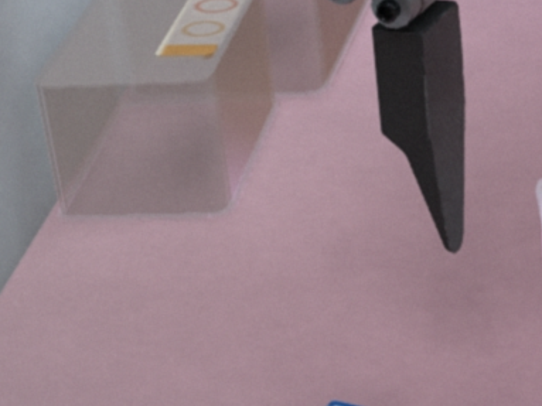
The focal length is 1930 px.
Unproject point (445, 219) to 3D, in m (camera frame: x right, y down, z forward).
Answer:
(0.041, 0.004, 0.450)

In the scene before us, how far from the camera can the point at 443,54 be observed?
0.436m

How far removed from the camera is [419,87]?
0.431 m

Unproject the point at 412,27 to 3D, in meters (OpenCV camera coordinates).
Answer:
(0.031, -0.039, 0.428)

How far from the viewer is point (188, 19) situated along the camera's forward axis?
0.617m

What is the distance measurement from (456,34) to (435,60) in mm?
12

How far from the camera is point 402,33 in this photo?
427 mm

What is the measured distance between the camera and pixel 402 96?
17.10 inches

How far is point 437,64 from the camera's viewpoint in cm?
43.4

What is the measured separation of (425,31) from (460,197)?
4.9cm

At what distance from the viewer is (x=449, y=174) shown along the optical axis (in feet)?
1.471

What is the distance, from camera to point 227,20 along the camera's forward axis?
0.612 m
